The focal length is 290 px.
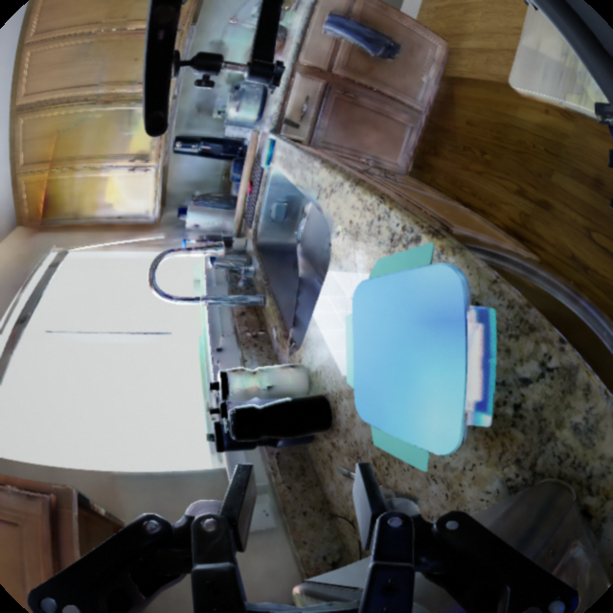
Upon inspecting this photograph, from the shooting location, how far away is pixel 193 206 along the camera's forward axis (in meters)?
1.421

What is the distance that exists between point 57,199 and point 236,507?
189.6 centimetres

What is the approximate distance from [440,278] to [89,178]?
69.03 inches

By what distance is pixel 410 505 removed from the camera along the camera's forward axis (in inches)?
3.25

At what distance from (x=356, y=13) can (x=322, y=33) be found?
213 mm

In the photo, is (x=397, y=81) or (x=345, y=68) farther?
(x=397, y=81)

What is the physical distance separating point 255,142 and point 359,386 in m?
1.311

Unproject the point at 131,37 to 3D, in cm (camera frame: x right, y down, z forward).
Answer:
(-86.0, -132.2, 75.5)

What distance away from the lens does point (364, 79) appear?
3.394 ft

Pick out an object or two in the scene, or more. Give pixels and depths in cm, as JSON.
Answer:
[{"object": "drawer", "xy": [294, 121], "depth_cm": 110.2}, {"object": "cabinet door", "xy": [107, 62], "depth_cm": 79.4}, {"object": "white bottle", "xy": [282, 385], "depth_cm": 63.8}]

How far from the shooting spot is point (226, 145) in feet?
4.402

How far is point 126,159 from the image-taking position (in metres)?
1.174

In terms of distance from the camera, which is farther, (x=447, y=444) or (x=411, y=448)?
(x=411, y=448)

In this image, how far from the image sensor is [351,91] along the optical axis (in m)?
1.068

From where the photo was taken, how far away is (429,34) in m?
0.891

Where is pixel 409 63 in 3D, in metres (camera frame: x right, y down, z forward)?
(0.525, -1.237, 1.012)

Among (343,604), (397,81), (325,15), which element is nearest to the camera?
(343,604)

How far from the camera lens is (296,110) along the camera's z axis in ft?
3.512
